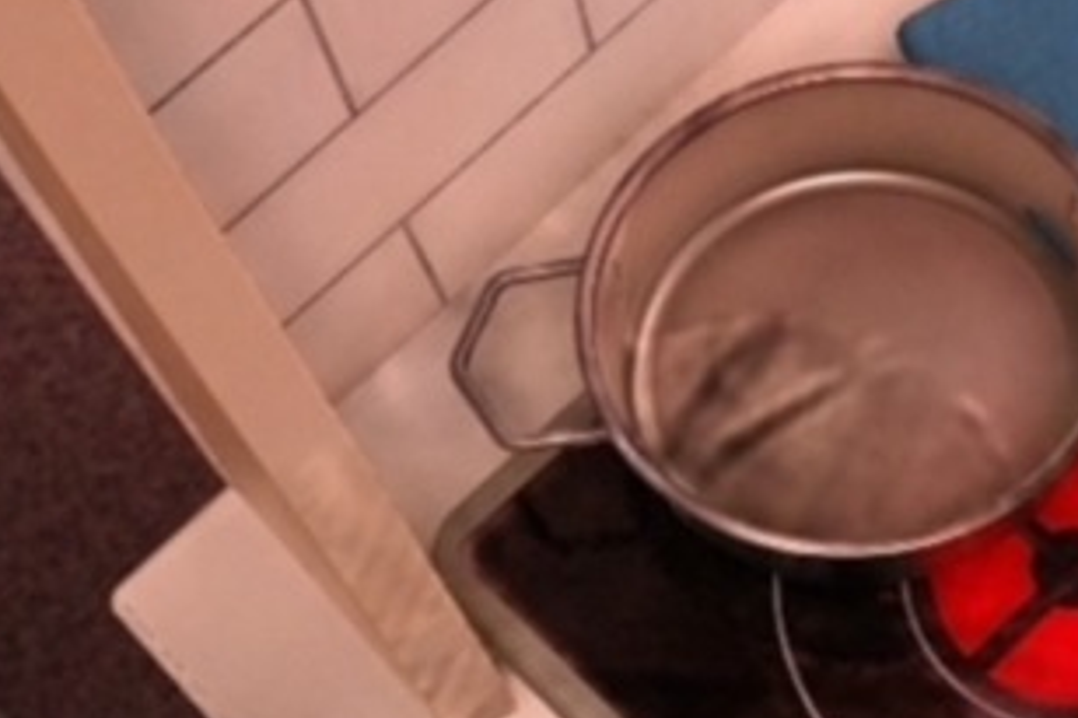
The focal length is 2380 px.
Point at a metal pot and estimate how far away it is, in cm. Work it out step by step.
Position in the image: (883, 422)
Edge pixels: (697, 108), (1032, 521)
Apparent size = sqrt((1032 - 697)^2 + (521 - 108)^2) = 532 px
Physical size: about 9.8 cm
Distance = focal length * physical size / apparent size = 2380 * 9.8 / 532 = 43.8 cm
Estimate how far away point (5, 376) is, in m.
1.263
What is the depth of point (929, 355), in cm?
44.6
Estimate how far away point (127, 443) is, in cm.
122.9
